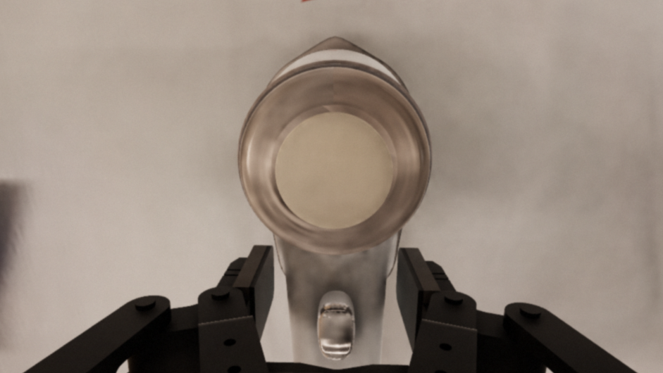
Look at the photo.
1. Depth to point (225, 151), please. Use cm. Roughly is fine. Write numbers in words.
Twenty-five centimetres
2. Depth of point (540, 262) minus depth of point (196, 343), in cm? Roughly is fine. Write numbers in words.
Sixteen centimetres
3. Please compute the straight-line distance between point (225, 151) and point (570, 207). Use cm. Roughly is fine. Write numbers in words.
Twenty-one centimetres
